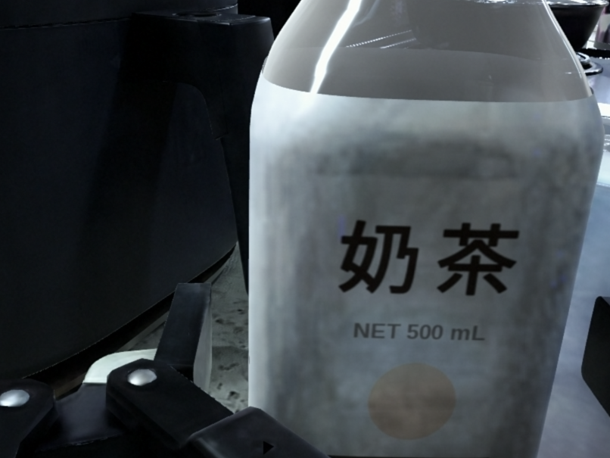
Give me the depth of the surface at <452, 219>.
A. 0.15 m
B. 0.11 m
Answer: B
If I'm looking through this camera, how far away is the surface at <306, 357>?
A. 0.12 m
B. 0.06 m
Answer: A
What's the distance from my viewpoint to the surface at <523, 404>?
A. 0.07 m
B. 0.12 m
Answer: B
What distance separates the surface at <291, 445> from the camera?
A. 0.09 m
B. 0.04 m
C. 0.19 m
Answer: A
